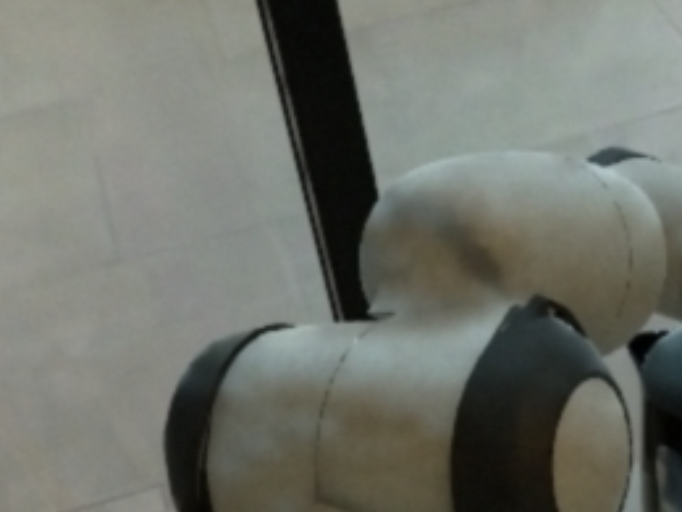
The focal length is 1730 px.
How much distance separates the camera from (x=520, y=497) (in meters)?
0.684

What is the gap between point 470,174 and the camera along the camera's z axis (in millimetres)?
792

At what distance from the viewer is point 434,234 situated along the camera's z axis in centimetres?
78.0

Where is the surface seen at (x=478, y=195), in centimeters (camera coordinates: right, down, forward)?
(6.2, -2.7, 78.2)

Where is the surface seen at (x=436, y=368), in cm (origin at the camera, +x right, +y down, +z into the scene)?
(4.0, 4.7, 71.7)

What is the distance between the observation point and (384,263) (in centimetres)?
79.6

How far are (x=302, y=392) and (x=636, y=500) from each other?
2.799ft

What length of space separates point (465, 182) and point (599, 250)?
0.080 metres

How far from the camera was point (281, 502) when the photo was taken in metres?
0.740

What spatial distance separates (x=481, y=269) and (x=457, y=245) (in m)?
0.015

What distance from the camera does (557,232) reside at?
797mm

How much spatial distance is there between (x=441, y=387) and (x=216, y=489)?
0.117m

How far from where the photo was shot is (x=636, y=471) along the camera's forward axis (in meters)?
1.561

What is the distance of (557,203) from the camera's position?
0.806m

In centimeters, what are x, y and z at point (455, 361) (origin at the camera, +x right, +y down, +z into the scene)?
(4.7, 4.4, 71.8)

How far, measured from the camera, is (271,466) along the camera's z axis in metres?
0.744

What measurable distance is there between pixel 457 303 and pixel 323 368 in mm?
68
